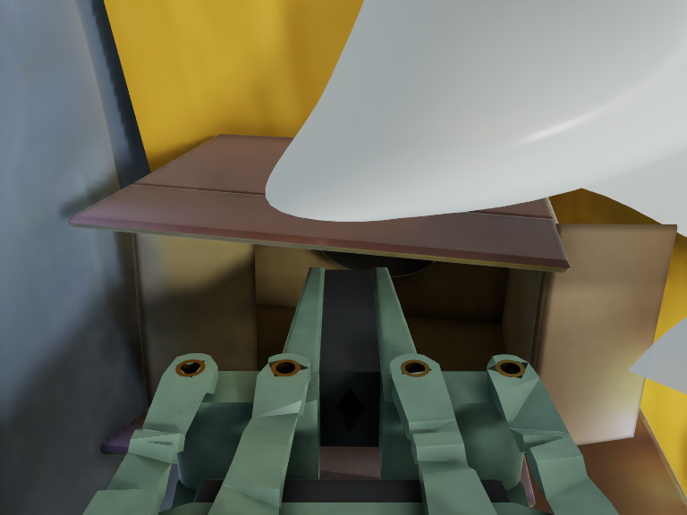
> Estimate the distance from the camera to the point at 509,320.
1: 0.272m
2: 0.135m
1
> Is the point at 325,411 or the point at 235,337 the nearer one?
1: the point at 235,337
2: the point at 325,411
2
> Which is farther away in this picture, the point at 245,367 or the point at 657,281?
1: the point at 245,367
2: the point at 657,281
1
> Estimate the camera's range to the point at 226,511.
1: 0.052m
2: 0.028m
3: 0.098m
3
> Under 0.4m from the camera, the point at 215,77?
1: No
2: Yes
2
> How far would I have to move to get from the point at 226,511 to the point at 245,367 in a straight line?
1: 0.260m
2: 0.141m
2
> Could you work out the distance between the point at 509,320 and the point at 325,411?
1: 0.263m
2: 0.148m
2
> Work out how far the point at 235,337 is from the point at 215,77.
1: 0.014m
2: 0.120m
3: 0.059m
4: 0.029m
2
